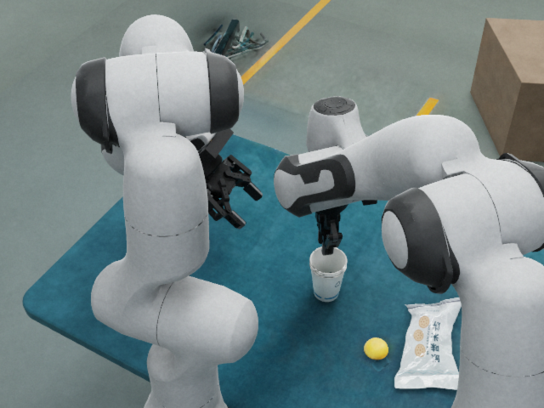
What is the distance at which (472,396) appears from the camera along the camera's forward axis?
886 millimetres

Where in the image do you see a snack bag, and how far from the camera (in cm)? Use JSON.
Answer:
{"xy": [426, 341], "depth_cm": 149.4}

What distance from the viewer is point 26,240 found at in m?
2.701

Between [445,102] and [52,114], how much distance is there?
1.613 metres

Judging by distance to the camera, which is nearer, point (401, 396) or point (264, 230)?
point (401, 396)

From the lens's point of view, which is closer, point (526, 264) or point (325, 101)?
point (526, 264)

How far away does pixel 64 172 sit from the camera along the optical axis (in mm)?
2947

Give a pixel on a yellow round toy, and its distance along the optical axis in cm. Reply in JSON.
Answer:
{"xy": [374, 351], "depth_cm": 149.5}

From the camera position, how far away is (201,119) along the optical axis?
990 millimetres

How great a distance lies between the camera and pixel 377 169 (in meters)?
1.014

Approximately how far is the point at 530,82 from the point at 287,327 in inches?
63.04

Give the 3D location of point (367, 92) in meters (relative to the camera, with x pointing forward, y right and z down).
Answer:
(3.283, 0.400, -0.468)

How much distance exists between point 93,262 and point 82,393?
0.750 meters

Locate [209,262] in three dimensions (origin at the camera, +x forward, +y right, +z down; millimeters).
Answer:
(1680, -134, 125)

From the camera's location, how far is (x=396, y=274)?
165.3 centimetres

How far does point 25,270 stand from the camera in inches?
102.63

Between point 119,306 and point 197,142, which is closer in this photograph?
point 119,306

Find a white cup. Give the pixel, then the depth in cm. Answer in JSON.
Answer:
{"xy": [329, 288], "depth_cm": 156.1}

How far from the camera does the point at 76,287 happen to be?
5.358 feet

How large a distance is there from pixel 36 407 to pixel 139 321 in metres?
1.302
